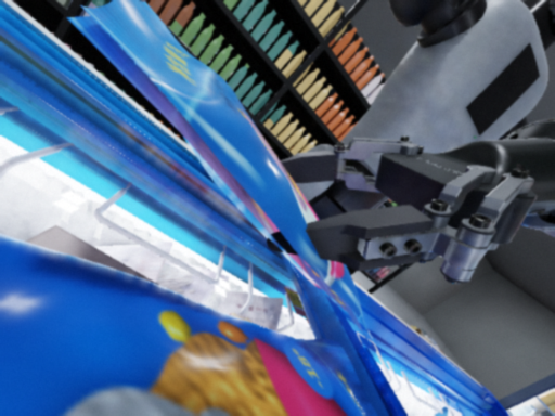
How far apart are the point at (364, 192) and the blue ice cream packet at (258, 168) in real space, point to point, in centimeters?
=> 47.1 cm
How far apart are the point at (250, 194) and the point at (395, 85) in real space, point to point, in centimeters?
=> 54.6 cm
How far apart are the point at (490, 205) and the point at (317, 400) in real space, point to point, in centimeters?
=> 8.6 cm
How far apart are the point at (397, 85) and the point at (357, 154) in real space, point to point, in centimeters?
=> 41.9 cm
In this picture, how far from the camera is the blue ice cream packet at (258, 168), in centimeters?
=> 6.7 cm
